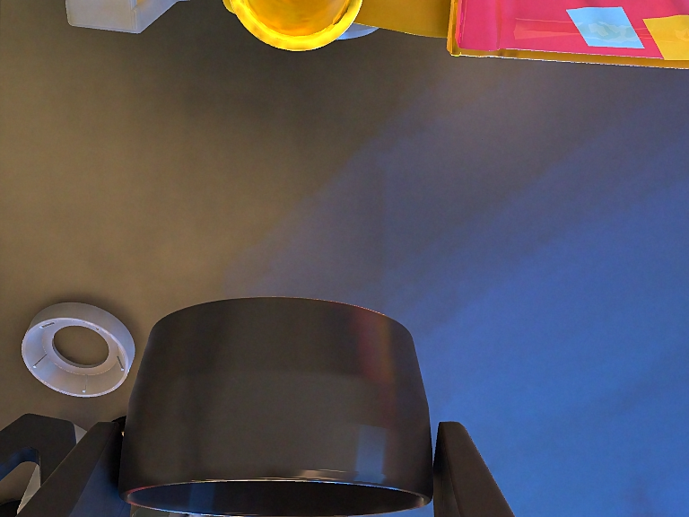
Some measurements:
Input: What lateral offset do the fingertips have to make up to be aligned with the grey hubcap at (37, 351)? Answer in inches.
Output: Close to 4.1 in left.
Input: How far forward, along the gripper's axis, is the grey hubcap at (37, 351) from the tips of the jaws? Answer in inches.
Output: The grey hubcap at (37, 351) is 5.1 in ahead.
